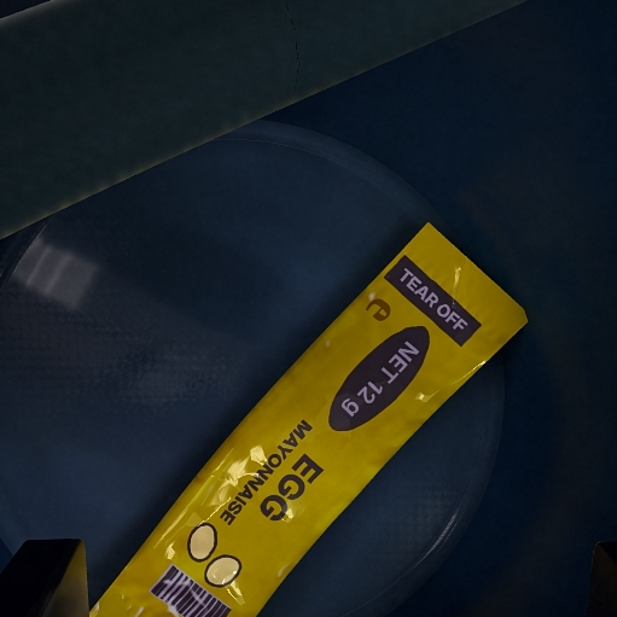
[request] Estimate how far from the lens point 149,92 is.
[reply] 3.5 cm.
[request] Please determine how far apart point 149,92 and the yellow packet at 330,442 are.
[reply] 13.1 cm.
[request] Give an estimate of the distance between point 22,424 and point 135,297.
[reply] 3.6 cm.
[request] Depth-wise, which is further back, point 506,163 or point 489,13?
[reply] Point 506,163.
[request] Under 6 cm from the camera, the yellow packet at 330,442?
[reply] No.
[request] How far into the scene is point 440,485, counting from the camera?
[reply] 17.2 cm.
